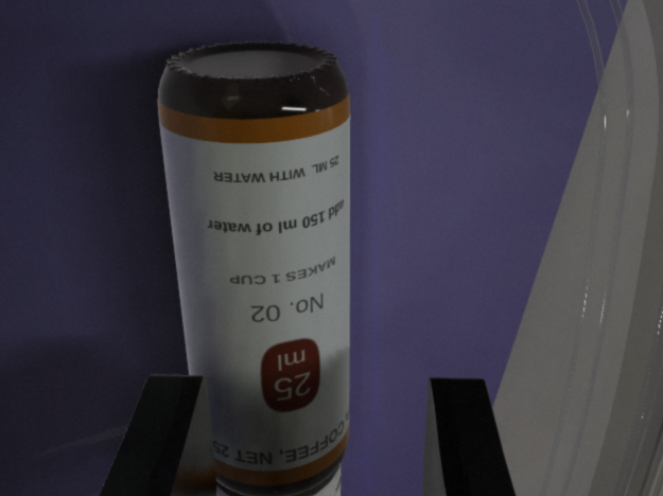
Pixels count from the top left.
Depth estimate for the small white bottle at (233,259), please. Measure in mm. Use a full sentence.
From the look of it, the small white bottle at (233,259) is 95 mm from the camera.
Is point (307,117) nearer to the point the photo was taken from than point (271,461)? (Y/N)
Y.
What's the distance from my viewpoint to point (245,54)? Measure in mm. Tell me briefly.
Point (245,54) sits 102 mm from the camera.
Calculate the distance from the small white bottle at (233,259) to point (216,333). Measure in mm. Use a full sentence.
As the crow flies, the small white bottle at (233,259) to point (216,333) is 12 mm.
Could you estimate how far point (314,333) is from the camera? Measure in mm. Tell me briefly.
The distance between the lens and point (314,333) is 102 mm.
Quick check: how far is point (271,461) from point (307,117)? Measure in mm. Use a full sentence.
In the real scene, point (271,461) and point (307,117) are separated by 50 mm, point to point.
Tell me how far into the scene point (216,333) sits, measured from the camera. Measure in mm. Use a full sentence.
In this image, the depth of point (216,333) is roughly 101 mm.
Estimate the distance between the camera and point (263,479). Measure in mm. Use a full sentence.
In this image, the depth of point (263,479) is roughly 111 mm.
